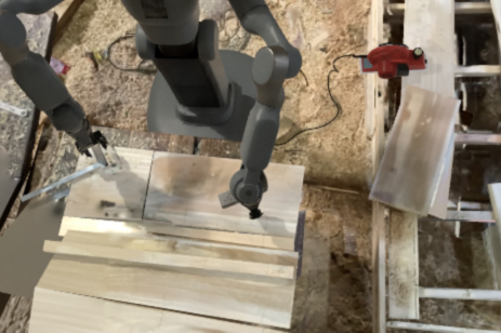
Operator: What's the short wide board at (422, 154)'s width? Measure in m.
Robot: 0.22
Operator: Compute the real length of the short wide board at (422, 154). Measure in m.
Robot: 0.51
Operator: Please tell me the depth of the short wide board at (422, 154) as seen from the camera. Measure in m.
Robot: 2.44
